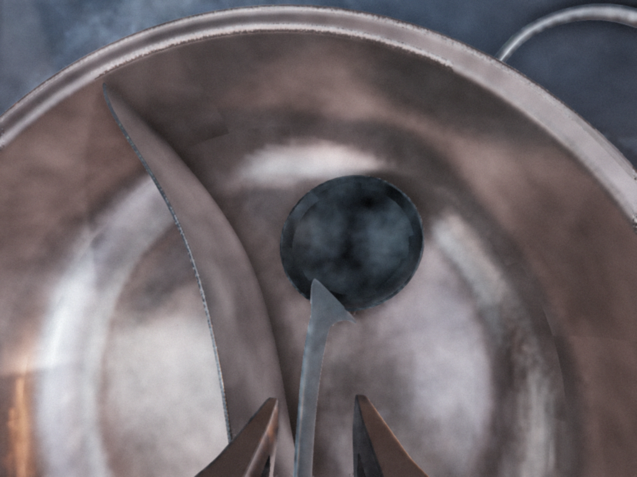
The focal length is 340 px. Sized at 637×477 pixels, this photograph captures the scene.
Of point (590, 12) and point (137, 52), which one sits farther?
point (137, 52)

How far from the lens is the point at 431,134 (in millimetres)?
153

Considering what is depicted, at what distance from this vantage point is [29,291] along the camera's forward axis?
18.2 cm

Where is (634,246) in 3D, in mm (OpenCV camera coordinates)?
(96, 3, 103)

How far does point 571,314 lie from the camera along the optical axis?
0.449 feet

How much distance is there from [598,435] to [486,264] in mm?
75

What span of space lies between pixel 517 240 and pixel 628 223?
1.92 inches

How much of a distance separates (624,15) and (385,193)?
0.101m

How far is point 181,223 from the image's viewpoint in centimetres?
12.9

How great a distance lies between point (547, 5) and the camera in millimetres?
121

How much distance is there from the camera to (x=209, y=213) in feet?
0.559

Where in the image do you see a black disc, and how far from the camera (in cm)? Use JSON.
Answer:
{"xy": [330, 243], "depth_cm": 18.1}

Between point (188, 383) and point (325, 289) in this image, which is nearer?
point (325, 289)

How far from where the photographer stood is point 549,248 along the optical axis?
5.42 inches

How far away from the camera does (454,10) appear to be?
144 millimetres

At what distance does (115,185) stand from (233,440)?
16.5 cm

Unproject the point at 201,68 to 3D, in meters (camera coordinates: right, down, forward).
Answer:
(-0.052, -0.076, 0.152)

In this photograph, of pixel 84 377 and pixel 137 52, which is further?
pixel 84 377
